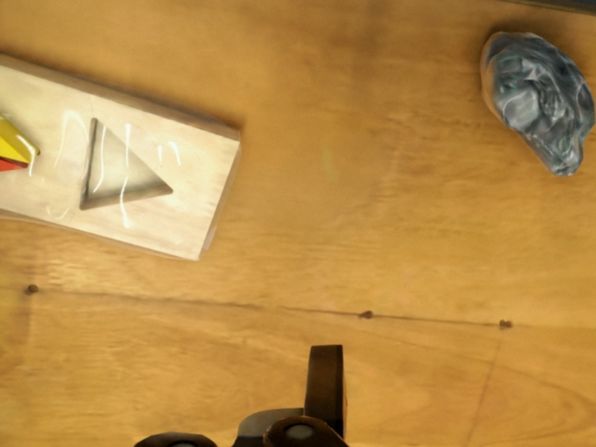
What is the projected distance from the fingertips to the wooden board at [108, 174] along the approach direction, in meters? Roughly 0.106 m
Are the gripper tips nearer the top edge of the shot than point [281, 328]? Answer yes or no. No
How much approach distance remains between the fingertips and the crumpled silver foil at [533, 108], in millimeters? Roughly 105 mm
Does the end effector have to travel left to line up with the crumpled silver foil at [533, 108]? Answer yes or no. No
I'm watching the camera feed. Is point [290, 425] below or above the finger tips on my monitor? Below
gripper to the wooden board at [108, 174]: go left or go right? Left
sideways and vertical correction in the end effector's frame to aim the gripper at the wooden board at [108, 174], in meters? 0.113 m to the left; 0.028 m up
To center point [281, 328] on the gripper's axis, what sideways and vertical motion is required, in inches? 2.1 in to the left; 1.9 in down
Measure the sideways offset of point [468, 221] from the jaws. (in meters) 0.028 m to the right
